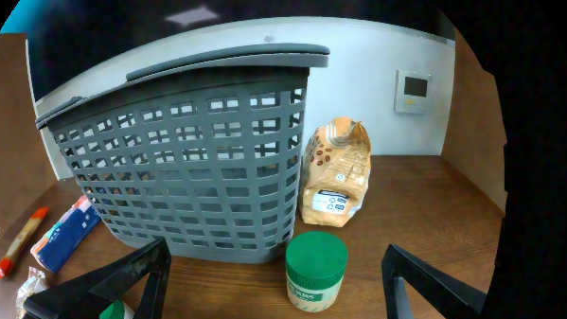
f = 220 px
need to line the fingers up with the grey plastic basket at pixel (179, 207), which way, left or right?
left
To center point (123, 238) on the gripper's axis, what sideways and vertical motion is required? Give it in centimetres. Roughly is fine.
left: 27 / down: 14
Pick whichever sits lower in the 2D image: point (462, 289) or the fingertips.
point (462, 289)
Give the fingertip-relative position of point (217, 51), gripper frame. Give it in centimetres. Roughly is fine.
left: 4 / up: 11 / forward: 8
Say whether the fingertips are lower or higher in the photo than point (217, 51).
lower
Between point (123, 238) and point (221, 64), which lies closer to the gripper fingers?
point (221, 64)
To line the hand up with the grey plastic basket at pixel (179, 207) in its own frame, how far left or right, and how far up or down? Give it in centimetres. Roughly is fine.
left: 19 / down: 14
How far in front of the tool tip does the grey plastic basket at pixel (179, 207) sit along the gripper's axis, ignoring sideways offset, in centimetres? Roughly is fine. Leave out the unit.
26
